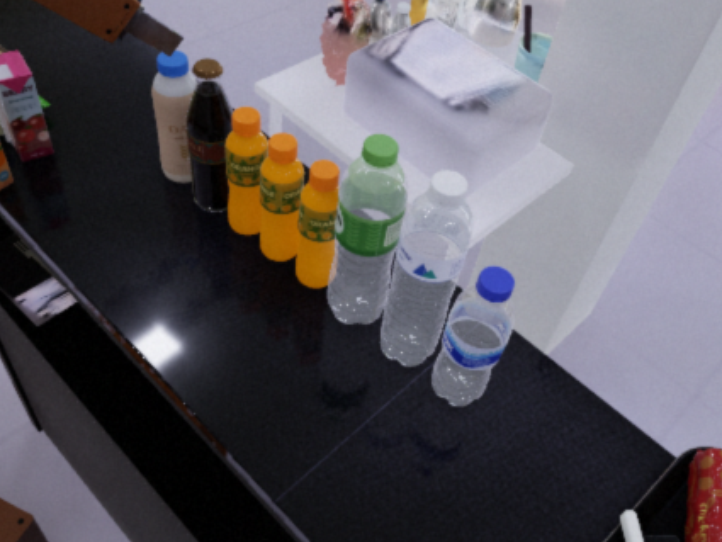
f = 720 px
Work out which of the small water bottle at pixel (x=485, y=327) and the flat rectangular panel at pixel (x=16, y=276) is closer to the camera.
Options: the small water bottle | the flat rectangular panel

the small water bottle

The small water bottle at pixel (x=485, y=327) and the berry drink carton at pixel (x=11, y=82): distance?
Options: 397 mm | 580 mm | 1243 mm | 849 mm

580 mm

how much farther is pixel (x=255, y=230) compared to the tall water bottle at pixel (x=430, y=294)
Options: 282 mm | 185 mm

185 mm

What distance separates the flat rectangular panel at pixel (x=16, y=276) from pixel (x=695, y=481)?
Options: 1069 mm | 540 mm | 273 mm

1069 mm

Determine whether the berry drink carton at pixel (x=11, y=82) is positioned at a distance of less than 300 mm from the camera.
Options: No | Yes

No

How far away does pixel (x=488, y=361) sit from the point where this was shot?
Options: 162 mm | 654 mm | 326 mm | 1314 mm

654 mm

What is the depth value of pixel (x=293, y=167)?
Options: 727 mm | 470 mm

727 mm

